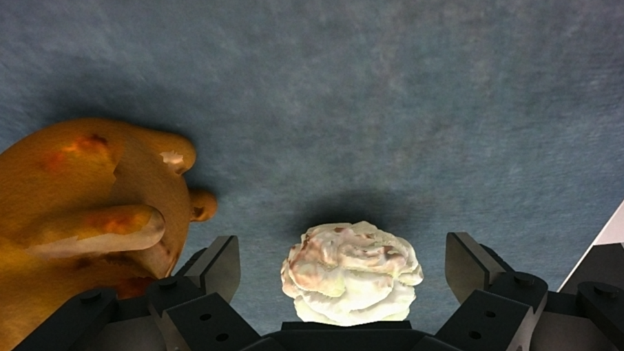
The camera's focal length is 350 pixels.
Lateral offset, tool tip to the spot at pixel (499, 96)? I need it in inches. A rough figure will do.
For the spot at pixel (499, 96): 4 in to the right.
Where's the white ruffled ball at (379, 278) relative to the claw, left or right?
Pretty sure it's right.
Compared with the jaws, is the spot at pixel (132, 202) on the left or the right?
Left, judging by the image.
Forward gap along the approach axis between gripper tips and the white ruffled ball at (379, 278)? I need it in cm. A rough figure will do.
11 cm more.
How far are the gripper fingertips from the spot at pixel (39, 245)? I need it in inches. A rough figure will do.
I'd put it at 6 in.
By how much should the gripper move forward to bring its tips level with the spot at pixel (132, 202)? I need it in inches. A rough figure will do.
Something like 2 in.
